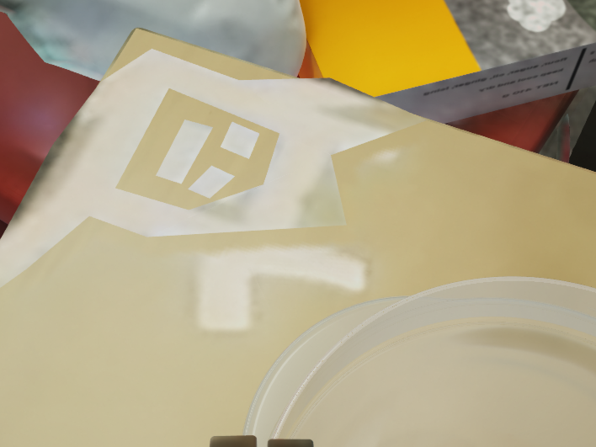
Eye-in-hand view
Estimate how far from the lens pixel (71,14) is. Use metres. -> The depth is 0.465 metres.
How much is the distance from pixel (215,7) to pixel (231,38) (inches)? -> About 0.7 inches.
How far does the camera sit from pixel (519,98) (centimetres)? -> The depth is 56.5 centimetres.
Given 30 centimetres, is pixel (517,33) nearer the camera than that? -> Nope
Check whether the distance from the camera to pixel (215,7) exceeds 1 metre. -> Nope
